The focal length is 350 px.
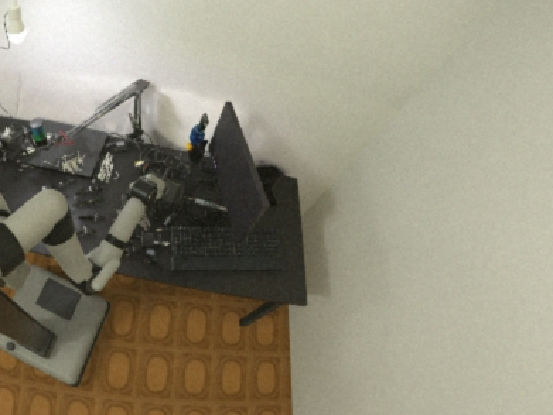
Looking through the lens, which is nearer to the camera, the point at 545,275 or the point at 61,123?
the point at 545,275

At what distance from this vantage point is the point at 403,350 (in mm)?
1133

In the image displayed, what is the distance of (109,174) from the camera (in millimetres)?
1276

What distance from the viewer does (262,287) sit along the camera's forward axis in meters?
1.328

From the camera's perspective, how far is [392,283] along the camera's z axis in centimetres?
127.8

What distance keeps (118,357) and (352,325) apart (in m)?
1.201

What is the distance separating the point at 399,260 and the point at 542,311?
623 mm

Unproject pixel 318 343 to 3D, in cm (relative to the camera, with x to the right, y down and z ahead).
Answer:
(22.4, 69.7, 168.8)

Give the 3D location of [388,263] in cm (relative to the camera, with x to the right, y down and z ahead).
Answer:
(44.5, 21.8, 132.6)

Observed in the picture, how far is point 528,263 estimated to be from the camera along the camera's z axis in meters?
0.757

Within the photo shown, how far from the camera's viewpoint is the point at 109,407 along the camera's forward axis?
1422 mm

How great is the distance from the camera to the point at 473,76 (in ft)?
3.339

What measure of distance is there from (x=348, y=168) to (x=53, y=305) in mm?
1613

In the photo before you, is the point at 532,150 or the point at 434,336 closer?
the point at 532,150

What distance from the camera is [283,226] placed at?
150.8 cm

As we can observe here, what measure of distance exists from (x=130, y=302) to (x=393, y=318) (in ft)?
4.440

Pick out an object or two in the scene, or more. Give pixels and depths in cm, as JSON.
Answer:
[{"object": "black keyboard", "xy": [188, 250], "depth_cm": 125.6}, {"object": "black monitor", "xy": [242, 198], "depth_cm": 114.6}]

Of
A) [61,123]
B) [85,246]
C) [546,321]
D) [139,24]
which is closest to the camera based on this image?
[546,321]
